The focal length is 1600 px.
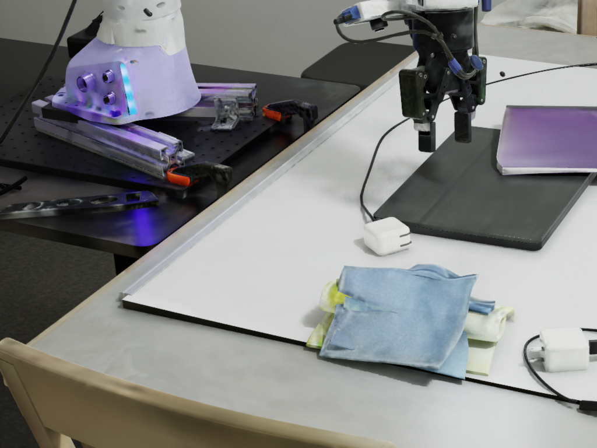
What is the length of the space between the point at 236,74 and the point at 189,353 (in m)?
0.933

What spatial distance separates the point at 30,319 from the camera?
3428 millimetres

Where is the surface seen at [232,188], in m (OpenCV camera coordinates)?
(-0.087, -0.047, 2.129)

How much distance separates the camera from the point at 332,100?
2.463 metres

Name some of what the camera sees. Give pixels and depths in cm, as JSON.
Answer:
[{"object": "blue cloth", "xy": [422, 335], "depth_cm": 166.8}, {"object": "charger cable", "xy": [536, 375], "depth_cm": 163.4}, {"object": "white charger", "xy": [384, 230], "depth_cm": 190.6}, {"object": "black cable", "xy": [390, 129], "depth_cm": 224.8}, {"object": "purple notebook", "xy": [536, 149], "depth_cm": 208.3}]

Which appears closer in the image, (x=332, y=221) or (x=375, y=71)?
(x=332, y=221)

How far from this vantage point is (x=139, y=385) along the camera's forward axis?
1425mm

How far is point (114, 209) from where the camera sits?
214.5 centimetres

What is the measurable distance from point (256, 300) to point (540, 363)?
13.61 inches

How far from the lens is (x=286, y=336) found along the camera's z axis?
1748 millimetres

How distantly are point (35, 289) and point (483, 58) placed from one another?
180.3 centimetres

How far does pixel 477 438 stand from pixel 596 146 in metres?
0.644

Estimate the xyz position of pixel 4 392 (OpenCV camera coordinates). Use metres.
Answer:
(-0.582, 0.333, 3.163)

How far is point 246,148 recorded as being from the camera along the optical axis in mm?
2298

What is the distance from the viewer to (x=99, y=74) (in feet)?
7.445

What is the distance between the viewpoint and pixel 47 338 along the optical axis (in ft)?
5.893

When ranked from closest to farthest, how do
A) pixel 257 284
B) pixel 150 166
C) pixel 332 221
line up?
pixel 257 284, pixel 332 221, pixel 150 166

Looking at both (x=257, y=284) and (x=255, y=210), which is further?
(x=255, y=210)
